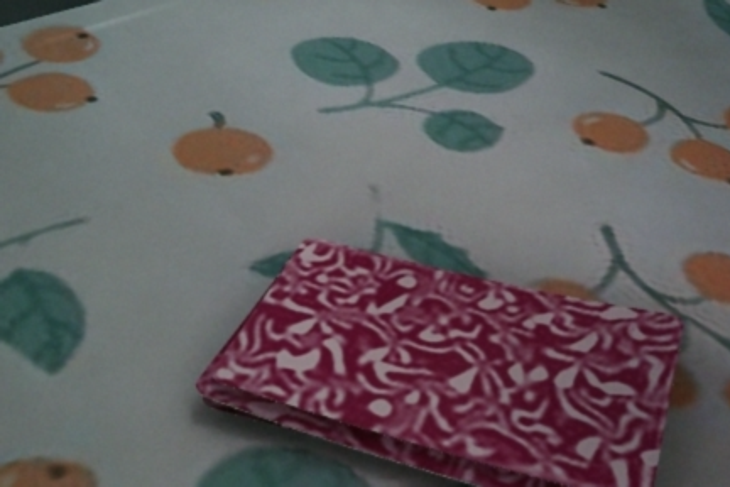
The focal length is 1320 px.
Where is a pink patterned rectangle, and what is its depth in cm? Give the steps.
Location: (592, 381)
Opposite edges: (248, 320), (667, 410)
Size in the image = sqrt((667 - 248)^2 + (410 - 320)^2) = 429 px
Real size ≈ 8.7 cm
Distance from the camera = focal length * real size / size in the image = 1320 * 8.7 / 429 = 26.8 cm
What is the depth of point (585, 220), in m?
0.331
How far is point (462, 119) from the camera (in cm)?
36.7
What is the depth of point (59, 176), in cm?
32.3
